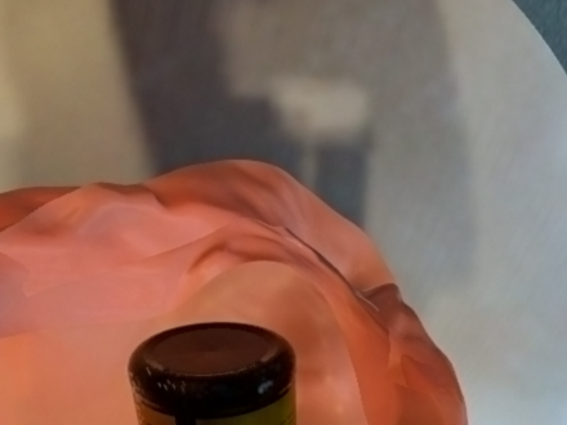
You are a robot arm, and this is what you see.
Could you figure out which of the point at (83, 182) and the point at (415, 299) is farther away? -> The point at (415, 299).
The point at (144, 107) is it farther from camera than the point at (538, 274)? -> Nope.
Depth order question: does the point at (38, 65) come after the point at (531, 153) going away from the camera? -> Nope.
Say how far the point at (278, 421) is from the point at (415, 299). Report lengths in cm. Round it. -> Approximately 10 centimetres.
